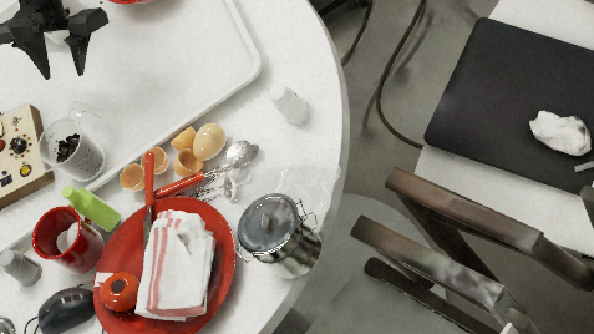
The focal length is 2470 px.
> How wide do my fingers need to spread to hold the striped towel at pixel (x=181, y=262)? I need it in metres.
0.10 m
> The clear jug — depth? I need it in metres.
3.99 m
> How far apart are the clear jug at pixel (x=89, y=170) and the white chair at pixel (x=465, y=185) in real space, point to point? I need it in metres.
0.62 m
